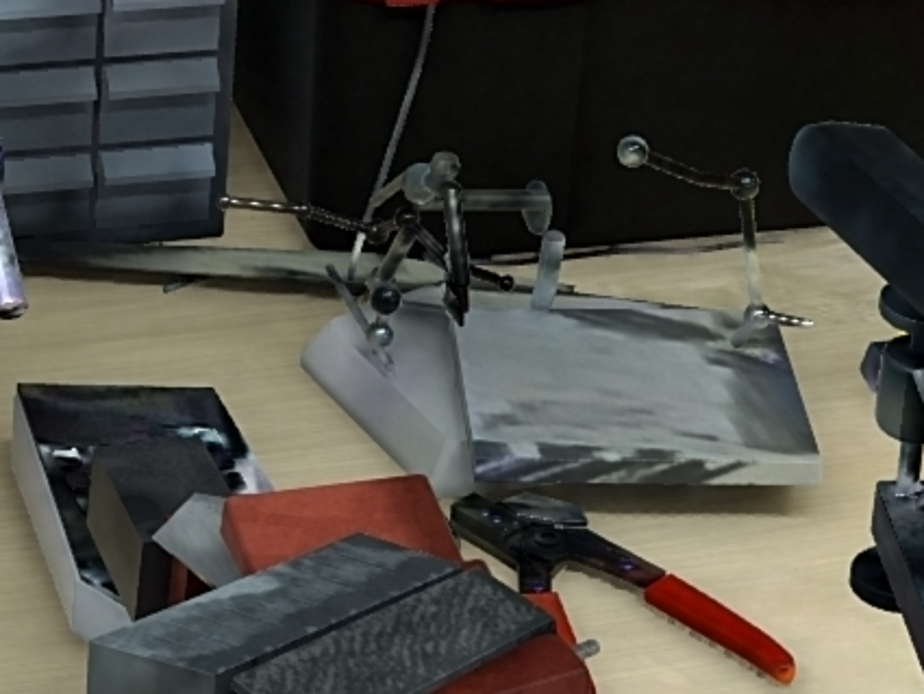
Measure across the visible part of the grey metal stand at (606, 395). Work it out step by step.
Physical span ≈ 15.8 cm
Opposite edges: (459, 394), (802, 397)
Span in the image = sqrt((802 - 459)^2 + (397 - 394)^2) = 343 px
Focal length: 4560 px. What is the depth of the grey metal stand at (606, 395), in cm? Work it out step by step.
Depth = focal length * physical span / span in the image = 4560 * 15.8 / 343 = 210.1 cm
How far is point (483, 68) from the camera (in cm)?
221.5
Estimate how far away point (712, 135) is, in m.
2.278
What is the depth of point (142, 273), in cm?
221.9
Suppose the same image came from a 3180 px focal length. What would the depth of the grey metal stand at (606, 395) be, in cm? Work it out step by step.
Depth = focal length * physical span / span in the image = 3180 * 15.8 / 343 = 146.5 cm
